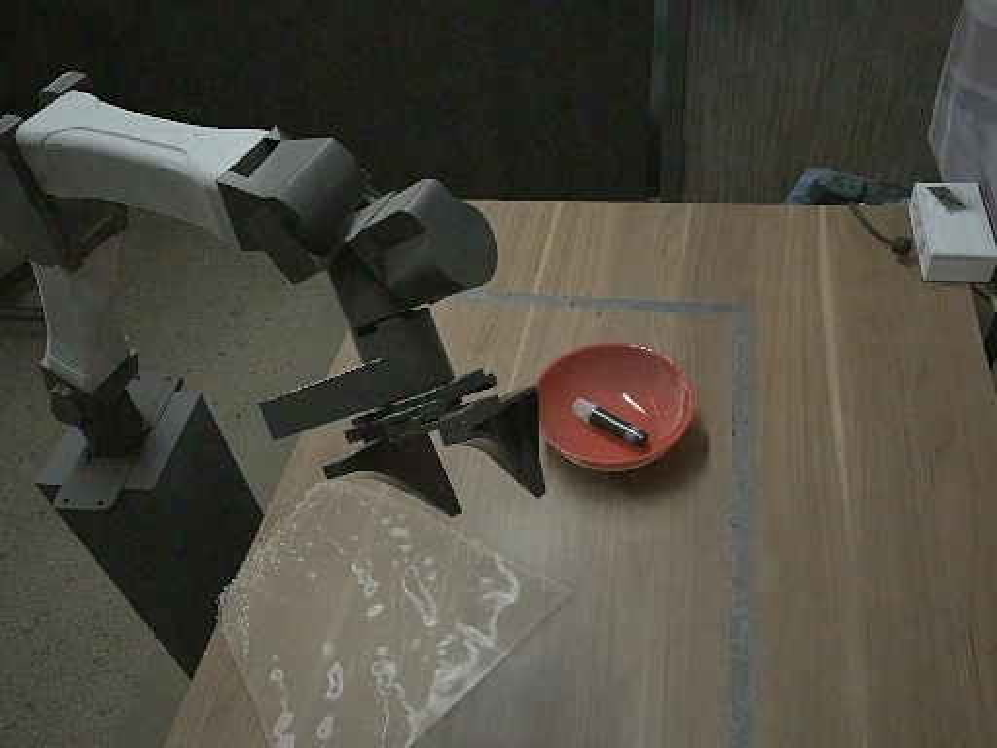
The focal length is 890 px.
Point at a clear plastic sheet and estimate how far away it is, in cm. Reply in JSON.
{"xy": [347, 639], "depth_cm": 79.1}
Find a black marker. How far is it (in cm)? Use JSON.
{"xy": [627, 433], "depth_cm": 88.9}
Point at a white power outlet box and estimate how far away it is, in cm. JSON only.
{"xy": [945, 256], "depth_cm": 99.8}
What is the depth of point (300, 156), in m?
0.571
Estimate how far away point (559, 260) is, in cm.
113.1
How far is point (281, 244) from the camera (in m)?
0.562
